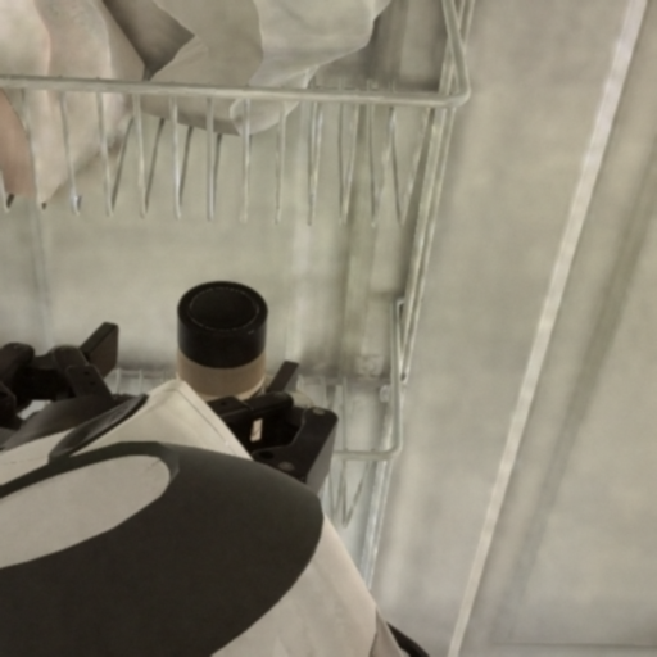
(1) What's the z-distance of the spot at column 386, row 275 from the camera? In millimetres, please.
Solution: 611 mm
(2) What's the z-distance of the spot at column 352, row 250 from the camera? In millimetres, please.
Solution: 610 mm
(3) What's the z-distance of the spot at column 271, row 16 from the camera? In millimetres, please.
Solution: 427 mm
